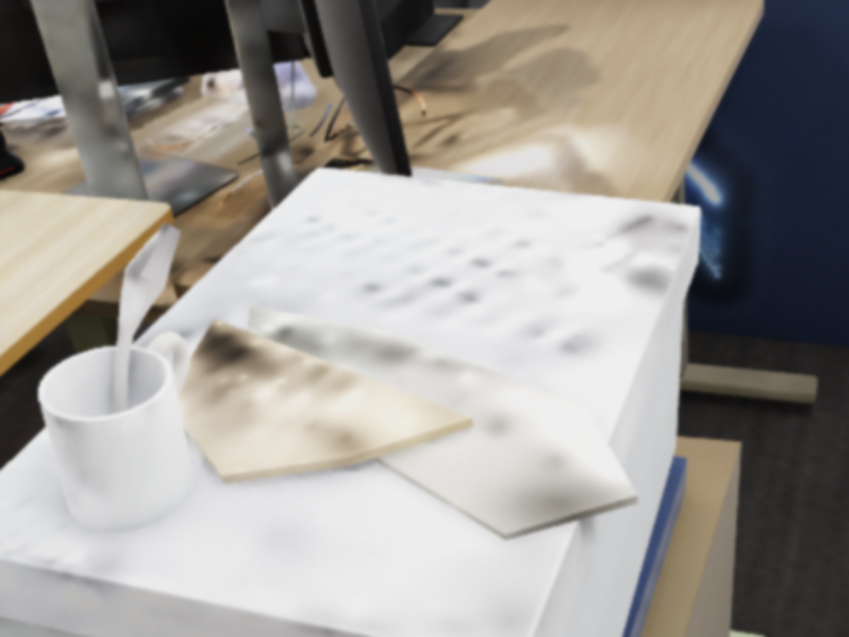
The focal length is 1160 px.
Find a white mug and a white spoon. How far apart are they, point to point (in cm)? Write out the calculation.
White mug: pixel (123, 489), depth ≈ 61.3 cm
White spoon: pixel (163, 246), depth ≈ 63.0 cm
Offset in the image plane ≈ 13.1 cm
Depth offset = 63.0 − 61.3 = 1.7 cm
Straight-line distance = √(offset in the image plane² + depth offset²) = √(13.1² + 1.7²) = 13.2 cm
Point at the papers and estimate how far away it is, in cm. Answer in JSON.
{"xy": [571, 464], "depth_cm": 65.5}
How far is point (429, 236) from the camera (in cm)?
90.1
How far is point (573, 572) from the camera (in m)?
0.630
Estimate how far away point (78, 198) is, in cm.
129.1
